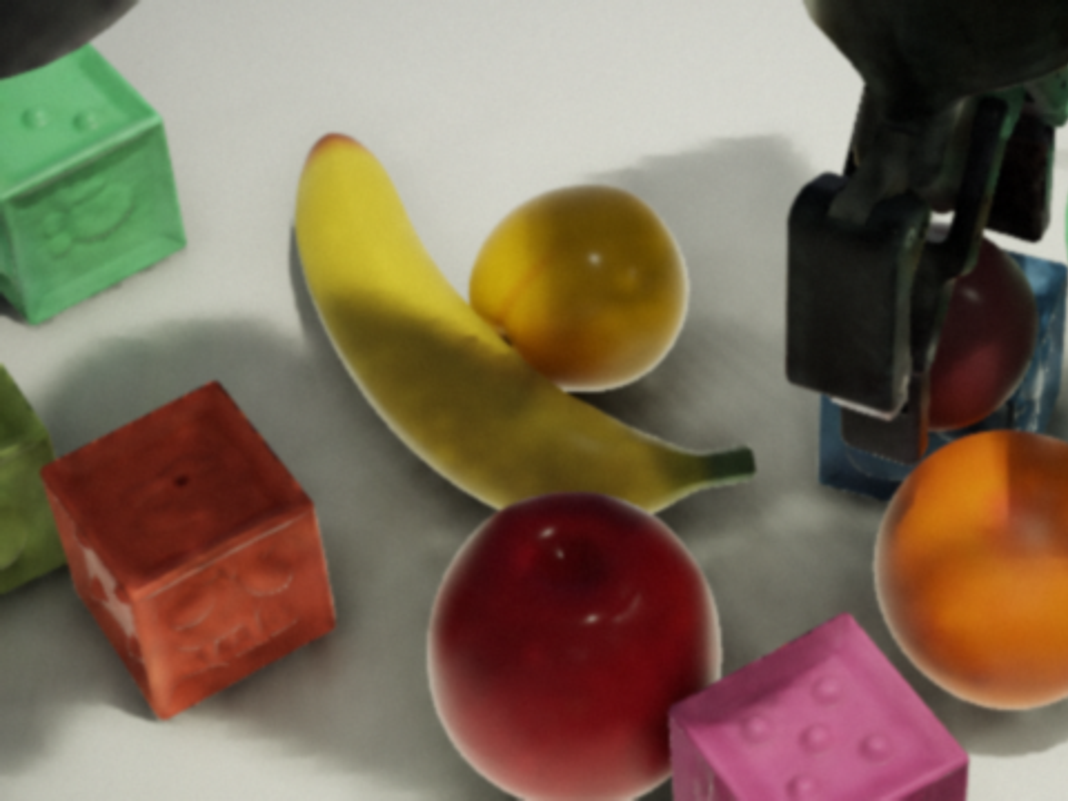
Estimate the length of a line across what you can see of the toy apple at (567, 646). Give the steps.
Real size ≈ 7.3 cm
Edges: (427, 646), (720, 646)
Size in the image = 720 - 427 = 293 px
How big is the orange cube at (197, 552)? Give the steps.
Real size ≈ 7.4 cm
Edges: (127, 422), (260, 667)
Size in the image = √((260 - 127)² + (667 - 422)²) = 279 px
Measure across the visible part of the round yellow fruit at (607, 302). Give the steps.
Real size ≈ 5.9 cm
Edges: (511, 211), (663, 355)
Size in the image = √((663 - 511)² + (355 - 211)²) = 209 px
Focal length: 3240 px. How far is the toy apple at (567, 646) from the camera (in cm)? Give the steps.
Distance = focal length · real size / size in the image = 3240 · 7.3 / 293 = 80.7 cm
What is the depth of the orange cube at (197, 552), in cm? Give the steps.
Distance = focal length · real size / size in the image = 3240 · 7.4 / 279 = 85.9 cm
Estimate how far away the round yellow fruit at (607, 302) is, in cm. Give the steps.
Distance = focal length · real size / size in the image = 3240 · 5.9 / 209 = 91.5 cm
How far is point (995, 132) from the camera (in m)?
0.749
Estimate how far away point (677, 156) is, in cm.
98.9
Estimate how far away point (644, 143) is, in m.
0.993
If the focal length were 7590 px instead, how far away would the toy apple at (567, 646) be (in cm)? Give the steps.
Distance = focal length · real size / size in the image = 7590 · 7.3 / 293 = 189.1 cm
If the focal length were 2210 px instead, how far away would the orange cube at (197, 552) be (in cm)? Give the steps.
Distance = focal length · real size / size in the image = 2210 · 7.4 / 279 = 58.6 cm
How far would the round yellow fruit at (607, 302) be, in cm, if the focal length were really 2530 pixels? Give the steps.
Distance = focal length · real size / size in the image = 2530 · 5.9 / 209 = 71.4 cm
